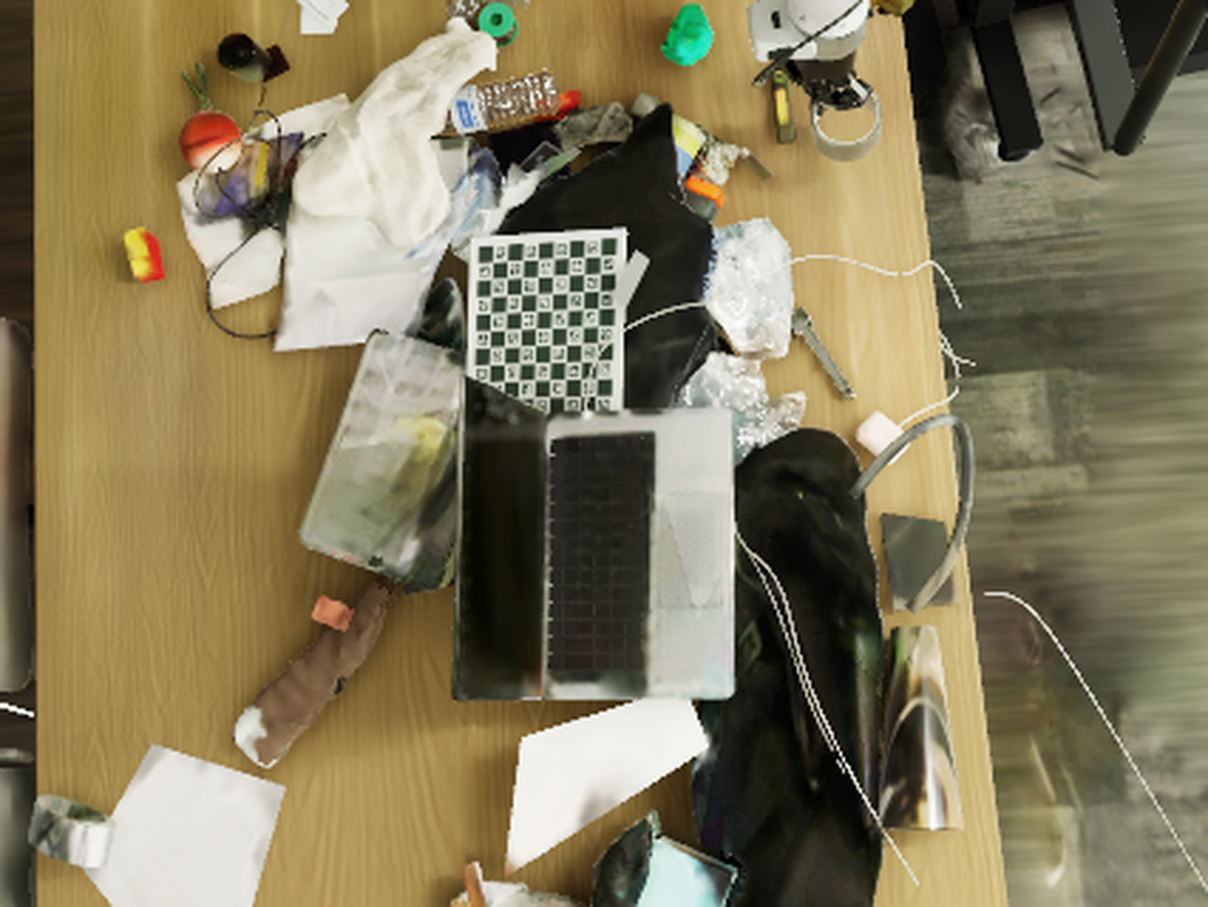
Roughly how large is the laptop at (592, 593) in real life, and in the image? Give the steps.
Physical size ≈ 34.3 cm
Edges: (592, 411), (592, 700)
Size in the image = 700 - 411 = 289 px
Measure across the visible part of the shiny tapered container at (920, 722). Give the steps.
Physical size ≈ 23.6 cm
Edges: (920, 627), (920, 830)
Size in the image = 830 - 627 = 203 px
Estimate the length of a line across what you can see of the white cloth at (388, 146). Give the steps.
Physical size ≈ 27.0 cm
Edges: (362, 217), (431, 37)
Size in the image = √((431 - 362)² + (217 - 37)²) = 193 px
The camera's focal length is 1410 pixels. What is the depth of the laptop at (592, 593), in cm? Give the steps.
Depth = focal length · physical size / size in the image = 1410 · 34.3 / 289 = 167.3 cm
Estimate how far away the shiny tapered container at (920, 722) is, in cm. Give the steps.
Depth = focal length · physical size / size in the image = 1410 · 23.6 / 203 = 163.9 cm
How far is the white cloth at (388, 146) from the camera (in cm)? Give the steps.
Depth = focal length · physical size / size in the image = 1410 · 27.0 / 193 = 197.3 cm
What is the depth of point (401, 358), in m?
1.780
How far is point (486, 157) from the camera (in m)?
1.857
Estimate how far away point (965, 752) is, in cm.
170.8
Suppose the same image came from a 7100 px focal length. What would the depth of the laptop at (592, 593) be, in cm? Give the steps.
Depth = focal length · physical size / size in the image = 7100 · 34.3 / 289 = 842.7 cm
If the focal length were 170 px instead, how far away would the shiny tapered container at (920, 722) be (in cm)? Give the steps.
Depth = focal length · physical size / size in the image = 170 · 23.6 / 203 = 19.8 cm
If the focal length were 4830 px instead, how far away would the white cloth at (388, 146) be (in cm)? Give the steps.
Depth = focal length · physical size / size in the image = 4830 · 27.0 / 193 = 675.7 cm
